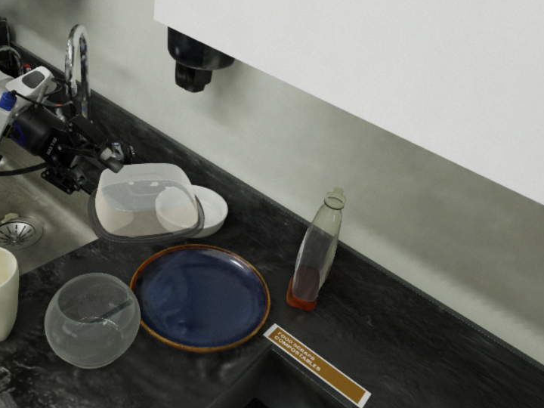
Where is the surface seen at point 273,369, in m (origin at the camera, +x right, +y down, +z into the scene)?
(0.003, 0.267, 0.746)

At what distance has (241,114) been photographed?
2.731 feet

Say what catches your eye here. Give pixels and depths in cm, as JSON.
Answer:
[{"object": "food tub", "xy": [133, 205], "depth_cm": 69.3}, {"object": "soap bottle", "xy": [307, 266], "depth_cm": 72.7}, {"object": "spout", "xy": [82, 35], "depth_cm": 87.2}]

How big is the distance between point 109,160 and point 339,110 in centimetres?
38.0

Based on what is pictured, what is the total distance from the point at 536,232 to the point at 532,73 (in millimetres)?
414

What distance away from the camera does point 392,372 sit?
2.380ft

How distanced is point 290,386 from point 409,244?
294mm

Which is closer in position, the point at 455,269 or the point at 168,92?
the point at 455,269

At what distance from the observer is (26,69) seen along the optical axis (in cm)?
110.4

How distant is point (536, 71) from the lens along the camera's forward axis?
26.0 centimetres

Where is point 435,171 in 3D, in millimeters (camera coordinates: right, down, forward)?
(233, -46, 657)

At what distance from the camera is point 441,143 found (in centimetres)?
30.7

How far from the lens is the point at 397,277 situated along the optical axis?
2.480 feet

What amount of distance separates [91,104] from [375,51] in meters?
0.921

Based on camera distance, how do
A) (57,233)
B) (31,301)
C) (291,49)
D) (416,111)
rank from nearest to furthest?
1. (416,111)
2. (291,49)
3. (31,301)
4. (57,233)

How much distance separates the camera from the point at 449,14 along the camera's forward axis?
276 millimetres

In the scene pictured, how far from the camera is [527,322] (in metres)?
0.658
